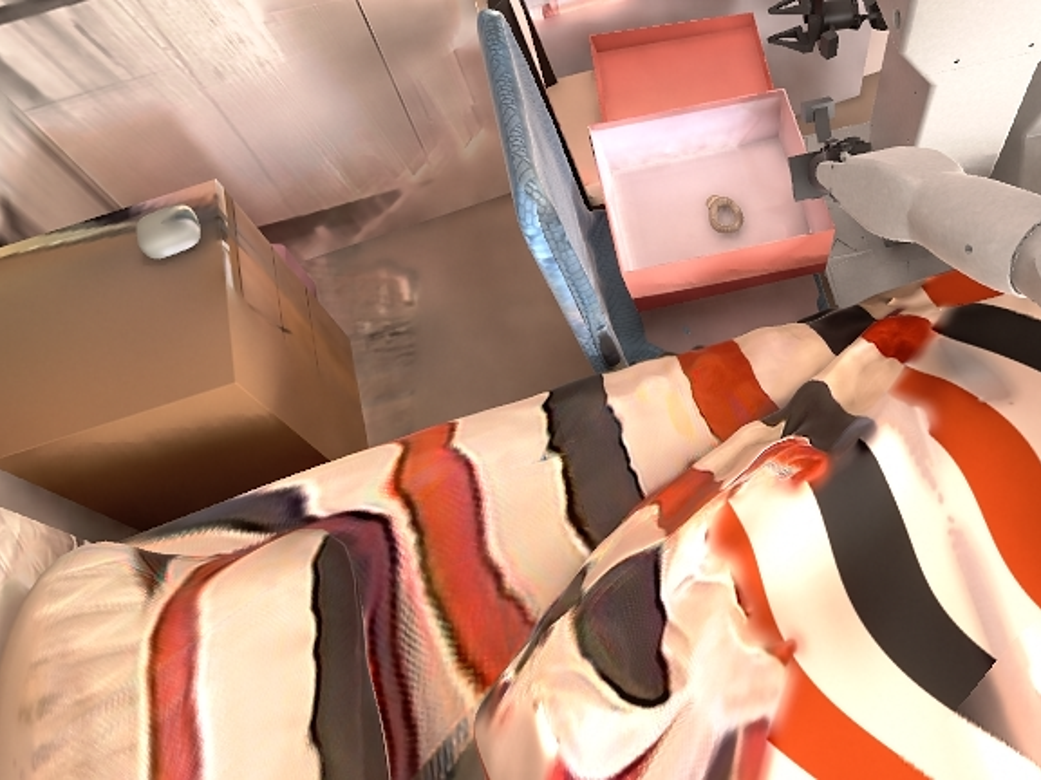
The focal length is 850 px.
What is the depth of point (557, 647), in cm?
99.5
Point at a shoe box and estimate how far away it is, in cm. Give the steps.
Pixel: (649, 219)
Opposite edges: (694, 104), (735, 290)
Size in pixels = √((735 − 694)² + (290 − 104)²) = 190 px
True size ≈ 32.6 cm
Depth = focal length × true size ÷ size in pixels = 850 × 32.6 ÷ 190 = 145.8 cm
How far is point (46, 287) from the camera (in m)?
1.363
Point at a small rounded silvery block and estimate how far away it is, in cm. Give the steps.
Pixel: (183, 232)
Opposite edges: (138, 243), (196, 220)
Size in pixels = √((196 − 138)² + (243 − 220)²) = 62 px
True size ≈ 9.3 cm
Depth = focal length × true size ÷ size in pixels = 850 × 9.3 ÷ 62 = 127.5 cm
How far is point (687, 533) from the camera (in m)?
1.036
